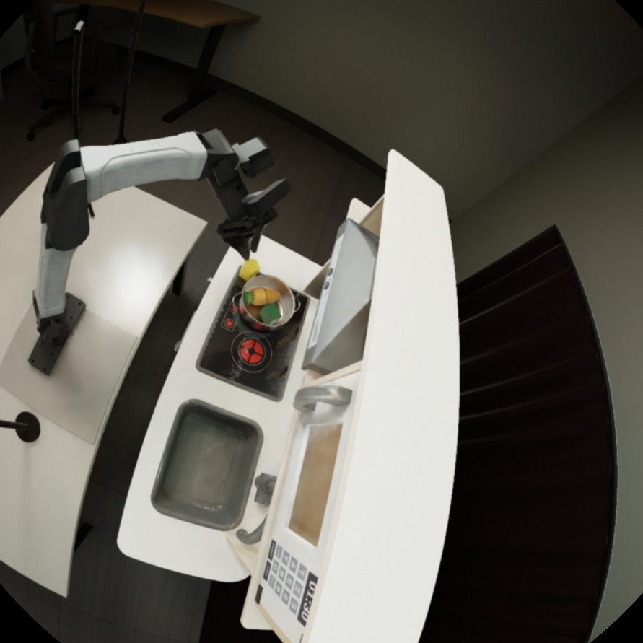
the spot at (617, 429) observed depth	71 centimeters
which nearer the spot at (315, 143) vs the spot at (60, 120)	the spot at (60, 120)
the spot at (303, 583) depth (from camera)	18 centimeters
